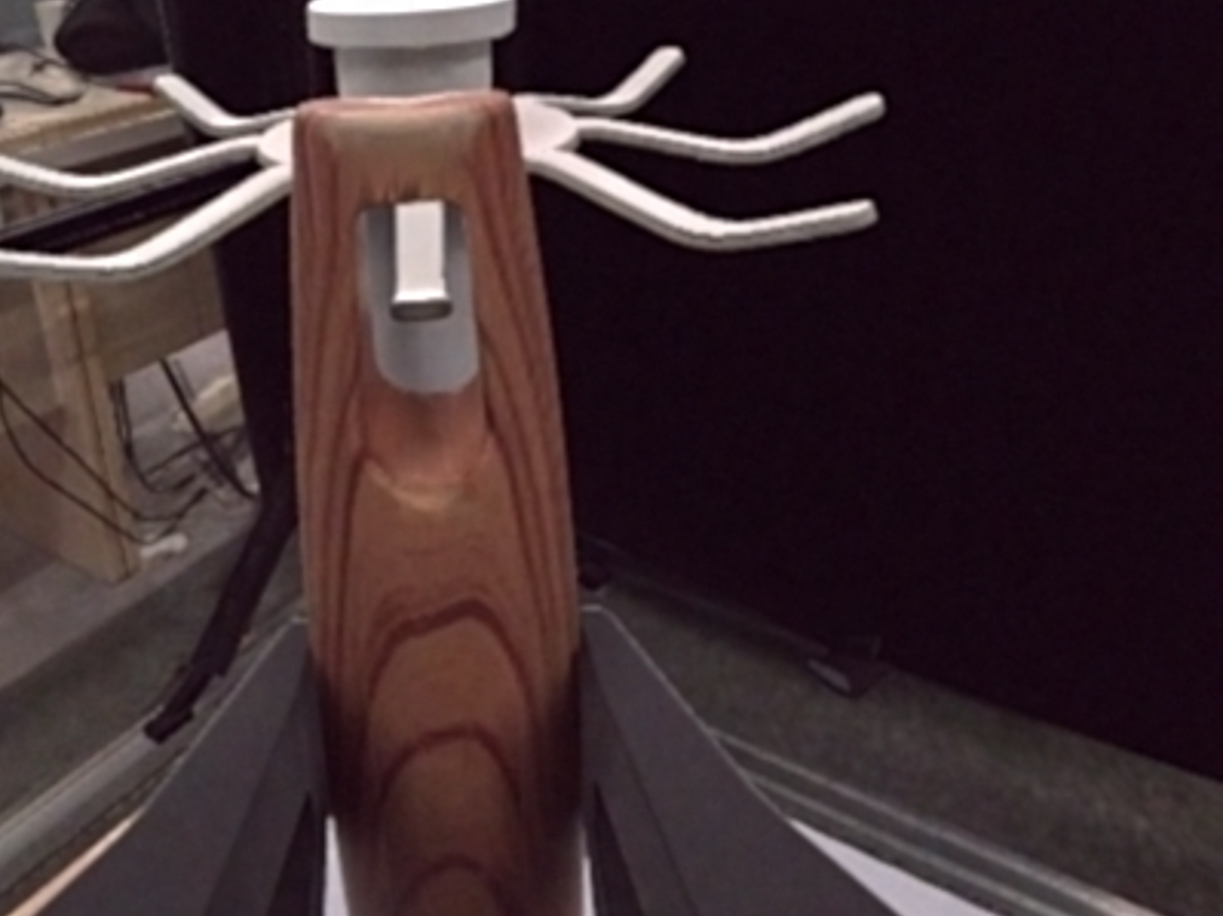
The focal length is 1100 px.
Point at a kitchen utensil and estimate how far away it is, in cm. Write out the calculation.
Location: (393, 571)
Endpoints: (306, 599), (576, 581)
Apparent size = sqrt((576 - 306)**2 + (599 - 581)**2) = 271 px
Actual size ~ 2.2 cm
Distance = focal length * actual size / apparent size = 1100 * 2.2 / 271 = 8.9 cm
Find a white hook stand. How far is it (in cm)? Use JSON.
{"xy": [553, 154], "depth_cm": 12.6}
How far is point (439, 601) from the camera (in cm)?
8.5
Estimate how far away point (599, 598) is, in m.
1.634
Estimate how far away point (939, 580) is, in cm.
137.6
